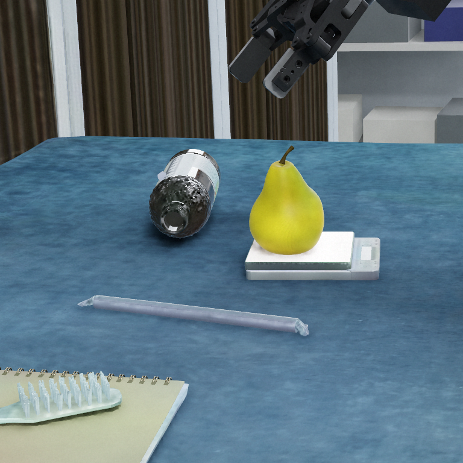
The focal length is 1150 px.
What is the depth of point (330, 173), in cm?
147.7
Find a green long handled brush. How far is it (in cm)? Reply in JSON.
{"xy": [9, 413], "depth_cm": 78.6}
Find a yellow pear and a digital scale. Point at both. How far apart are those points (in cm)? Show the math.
Yellow pear: pixel (277, 220), depth ≈ 107.3 cm
Digital scale: pixel (358, 256), depth ≈ 110.6 cm
Gap in the image plane ≈ 8.6 cm
Depth gap = 110.6 - 107.3 = 3.3 cm
Distance = sqrt(gap in the image plane^2 + depth gap^2) = sqrt(8.6^2 + 3.3^2) = 9.2 cm
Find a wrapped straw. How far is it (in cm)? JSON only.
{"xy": [260, 318], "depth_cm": 95.9}
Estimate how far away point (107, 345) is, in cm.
94.2
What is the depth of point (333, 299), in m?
1.022
